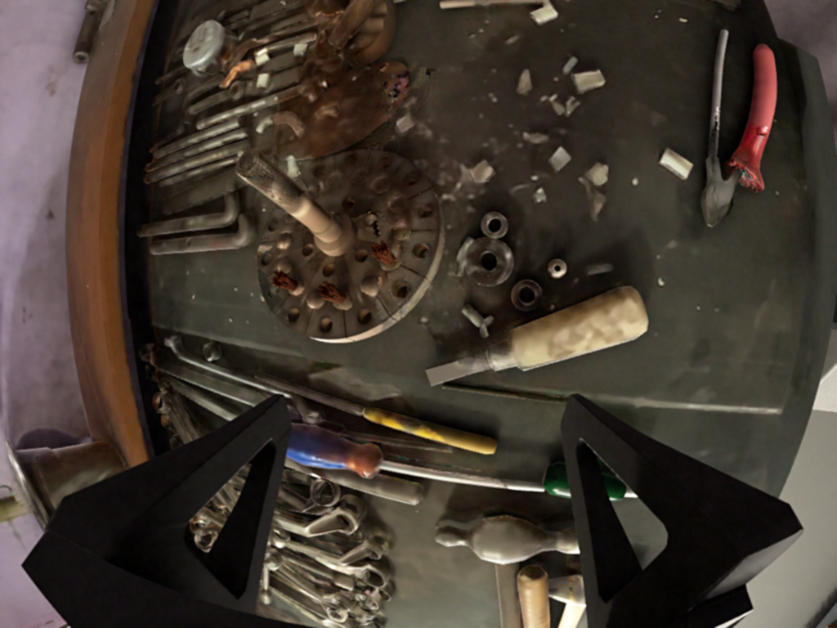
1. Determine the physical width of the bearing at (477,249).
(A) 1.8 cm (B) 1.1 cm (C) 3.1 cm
C
